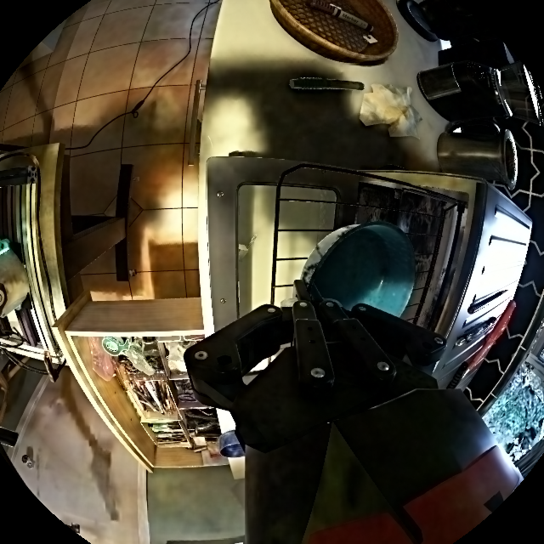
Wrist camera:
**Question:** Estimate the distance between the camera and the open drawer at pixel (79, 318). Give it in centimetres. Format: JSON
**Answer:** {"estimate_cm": 40.5}

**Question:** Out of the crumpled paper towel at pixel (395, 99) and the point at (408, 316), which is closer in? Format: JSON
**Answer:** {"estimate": "crumpled paper towel at pixel (395, 99)"}

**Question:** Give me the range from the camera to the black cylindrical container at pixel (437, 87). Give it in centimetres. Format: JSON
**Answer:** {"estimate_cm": 26.2}

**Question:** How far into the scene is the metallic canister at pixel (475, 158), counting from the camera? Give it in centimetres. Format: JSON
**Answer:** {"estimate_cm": 28.5}

